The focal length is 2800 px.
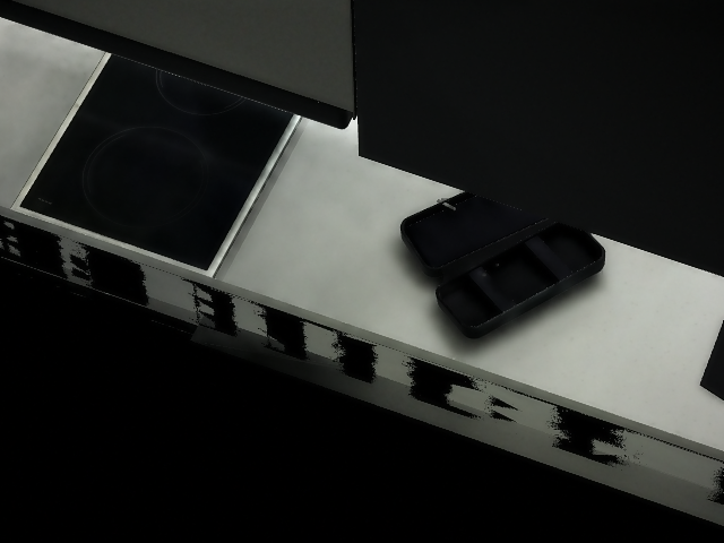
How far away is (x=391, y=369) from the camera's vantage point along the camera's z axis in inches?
142.69

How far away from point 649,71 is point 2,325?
1.48 metres

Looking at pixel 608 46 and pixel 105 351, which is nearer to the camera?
pixel 608 46

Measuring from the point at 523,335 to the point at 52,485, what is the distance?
1068mm

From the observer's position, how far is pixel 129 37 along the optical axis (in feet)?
10.60

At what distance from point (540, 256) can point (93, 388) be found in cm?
78.1

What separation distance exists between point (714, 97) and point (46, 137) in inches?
50.40

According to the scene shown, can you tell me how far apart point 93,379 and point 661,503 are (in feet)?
3.19

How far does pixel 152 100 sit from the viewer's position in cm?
391.1

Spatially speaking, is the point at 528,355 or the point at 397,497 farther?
the point at 397,497

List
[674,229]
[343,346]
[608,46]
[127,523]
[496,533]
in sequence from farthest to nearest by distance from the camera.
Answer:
1. [127,523]
2. [496,533]
3. [343,346]
4. [674,229]
5. [608,46]

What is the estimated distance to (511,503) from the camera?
3798mm

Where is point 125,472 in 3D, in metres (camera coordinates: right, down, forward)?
(-0.364, 0.309, 4.310)

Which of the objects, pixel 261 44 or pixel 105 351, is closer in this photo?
pixel 261 44

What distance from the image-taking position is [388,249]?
12.355 ft

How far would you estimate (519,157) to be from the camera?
3105mm

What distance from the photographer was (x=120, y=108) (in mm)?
3904

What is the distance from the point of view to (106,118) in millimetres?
3894

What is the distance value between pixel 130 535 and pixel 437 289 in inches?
36.46

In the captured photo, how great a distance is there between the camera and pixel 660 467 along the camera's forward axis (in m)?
3.55

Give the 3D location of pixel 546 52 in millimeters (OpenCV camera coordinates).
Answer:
(194, -229, 2939)

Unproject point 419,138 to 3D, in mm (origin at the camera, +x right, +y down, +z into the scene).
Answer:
(64, -150, 3155)

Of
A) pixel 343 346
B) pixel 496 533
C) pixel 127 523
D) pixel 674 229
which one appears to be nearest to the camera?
pixel 674 229
